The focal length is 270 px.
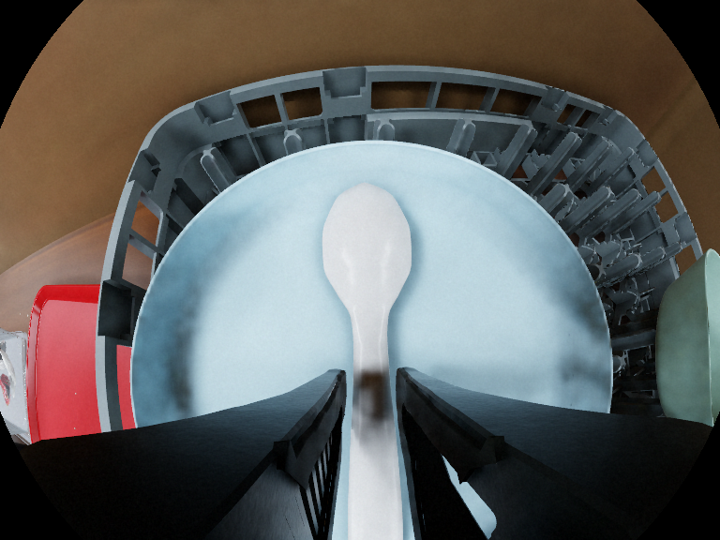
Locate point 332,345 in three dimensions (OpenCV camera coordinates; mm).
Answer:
(-10, 27, 93)

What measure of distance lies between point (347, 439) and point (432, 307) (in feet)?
0.19

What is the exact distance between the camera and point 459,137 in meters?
0.14

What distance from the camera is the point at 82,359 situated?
0.17 meters

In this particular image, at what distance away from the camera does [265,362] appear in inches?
3.55

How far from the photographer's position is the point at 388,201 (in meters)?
0.10

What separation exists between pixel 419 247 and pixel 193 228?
9.0 cm

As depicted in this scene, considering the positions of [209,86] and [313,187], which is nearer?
[313,187]

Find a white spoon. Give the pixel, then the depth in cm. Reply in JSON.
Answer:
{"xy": [350, 244], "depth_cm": 9.2}

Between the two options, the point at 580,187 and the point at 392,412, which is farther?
the point at 580,187

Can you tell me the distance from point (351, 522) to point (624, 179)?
419 millimetres

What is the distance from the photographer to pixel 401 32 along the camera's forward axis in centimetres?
13.2

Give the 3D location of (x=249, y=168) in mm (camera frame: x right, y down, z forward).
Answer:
(-107, -99, 230)

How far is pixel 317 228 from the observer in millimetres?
108

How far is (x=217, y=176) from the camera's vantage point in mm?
145

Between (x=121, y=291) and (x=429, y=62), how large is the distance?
263 mm

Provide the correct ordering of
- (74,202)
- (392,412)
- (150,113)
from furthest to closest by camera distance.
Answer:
(74,202) → (150,113) → (392,412)

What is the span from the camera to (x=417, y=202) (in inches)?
4.41
